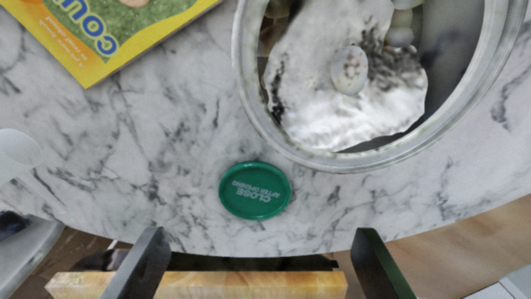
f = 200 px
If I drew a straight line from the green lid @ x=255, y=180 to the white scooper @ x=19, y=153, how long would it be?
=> 237 mm
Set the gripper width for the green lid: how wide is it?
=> 85 mm
